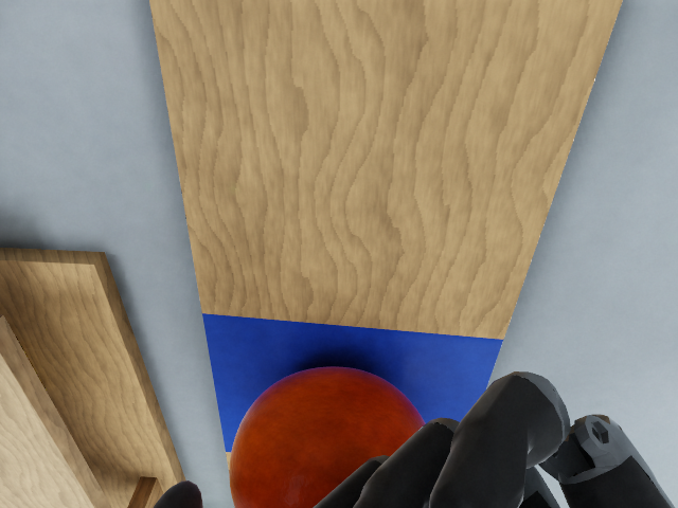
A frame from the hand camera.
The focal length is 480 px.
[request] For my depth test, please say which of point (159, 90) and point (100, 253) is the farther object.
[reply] point (100, 253)
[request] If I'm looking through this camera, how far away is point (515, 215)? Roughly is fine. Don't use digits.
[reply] fourteen centimetres
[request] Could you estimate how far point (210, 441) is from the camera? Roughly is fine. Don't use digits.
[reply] twenty-four centimetres
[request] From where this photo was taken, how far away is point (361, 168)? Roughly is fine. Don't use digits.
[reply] fourteen centimetres
